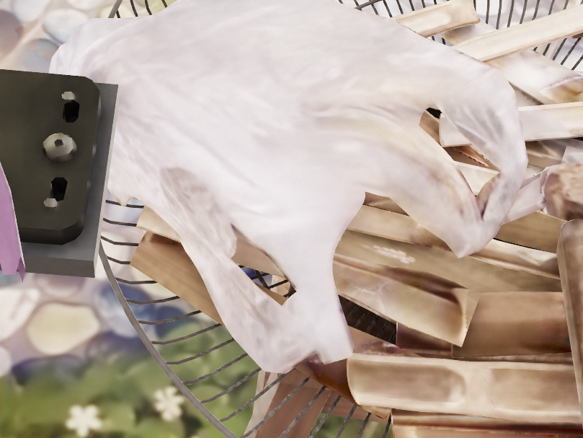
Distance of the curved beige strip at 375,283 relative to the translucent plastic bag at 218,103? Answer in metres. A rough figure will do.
0.14 m
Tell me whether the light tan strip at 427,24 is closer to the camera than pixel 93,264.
No
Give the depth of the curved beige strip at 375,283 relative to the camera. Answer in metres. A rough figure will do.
Roughly 0.63 m.
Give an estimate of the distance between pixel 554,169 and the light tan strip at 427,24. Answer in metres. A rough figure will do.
About 0.14 m.
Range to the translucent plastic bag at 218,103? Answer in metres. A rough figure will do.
Looks like 0.55 m.
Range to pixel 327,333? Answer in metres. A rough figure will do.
0.58 m or so.
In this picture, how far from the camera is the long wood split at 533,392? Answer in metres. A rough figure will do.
The camera is 0.62 m from the long wood split at 533,392.
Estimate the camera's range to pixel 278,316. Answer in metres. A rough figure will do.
Roughly 0.57 m from the viewpoint.
